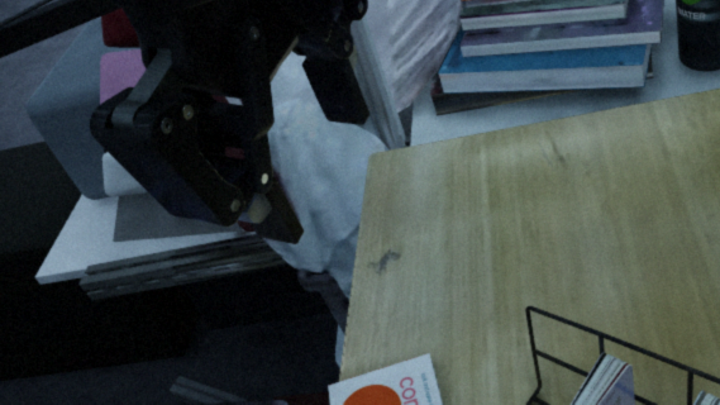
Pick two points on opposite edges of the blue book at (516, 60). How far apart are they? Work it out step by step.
True size ~ 28.0 cm
Edges: (444, 60), (649, 60)
Size in pixels = 649 - 444 = 205 px
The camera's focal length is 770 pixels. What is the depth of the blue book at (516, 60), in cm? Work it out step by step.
Depth = focal length * true size / size in pixels = 770 * 28.0 / 205 = 105.2 cm
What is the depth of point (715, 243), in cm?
74.0
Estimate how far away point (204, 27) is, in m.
0.26
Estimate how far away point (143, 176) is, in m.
0.26
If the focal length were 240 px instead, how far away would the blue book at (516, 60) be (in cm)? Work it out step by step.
Depth = focal length * true size / size in pixels = 240 * 28.0 / 205 = 32.8 cm
